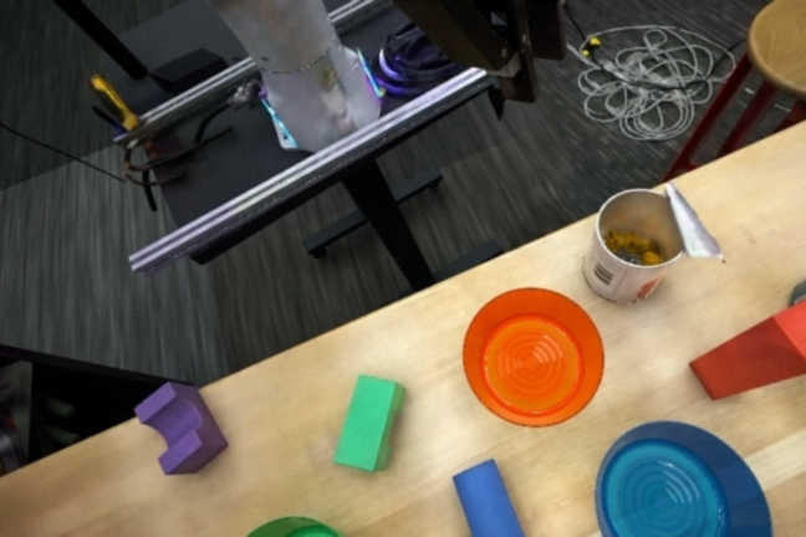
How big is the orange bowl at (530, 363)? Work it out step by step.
Actual span ≈ 12.2 cm
Edges: (462, 357), (604, 357)
Span in pixels = 604 − 462 = 142 px
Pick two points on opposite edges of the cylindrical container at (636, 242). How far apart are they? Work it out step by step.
Actual span ≈ 11.5 cm
Edges: (582, 267), (697, 216)
Span in pixels = √((697 − 582)² + (267 − 216)²) = 126 px
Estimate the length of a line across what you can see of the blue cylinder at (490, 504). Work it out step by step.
Actual span ≈ 3.7 cm
Edges: (465, 514), (509, 497)
Span in pixels = √((509 − 465)² + (514 − 497)²) = 47 px
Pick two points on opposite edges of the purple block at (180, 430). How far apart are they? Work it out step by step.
Actual span ≈ 8.4 cm
Edges: (158, 389), (201, 468)
Span in pixels = √((201 − 158)² + (468 − 389)²) = 90 px
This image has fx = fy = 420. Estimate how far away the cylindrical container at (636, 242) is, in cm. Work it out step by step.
Depth = focal length × actual span / span in pixels = 420 × 11.5 / 126 = 38.3 cm
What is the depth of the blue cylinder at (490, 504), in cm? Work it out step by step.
Depth = focal length × actual span / span in pixels = 420 × 3.7 / 47 = 33.1 cm
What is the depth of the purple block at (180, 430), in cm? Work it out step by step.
Depth = focal length × actual span / span in pixels = 420 × 8.4 / 90 = 39.2 cm
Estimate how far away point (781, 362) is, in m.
0.263
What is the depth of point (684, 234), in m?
0.341
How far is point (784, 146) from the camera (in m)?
0.470
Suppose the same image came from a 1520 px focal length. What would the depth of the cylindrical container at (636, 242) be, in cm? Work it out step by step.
Depth = focal length × actual span / span in pixels = 1520 × 11.5 / 126 = 138.7 cm
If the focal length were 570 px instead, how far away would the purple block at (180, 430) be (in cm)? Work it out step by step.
Depth = focal length × actual span / span in pixels = 570 × 8.4 / 90 = 53.2 cm
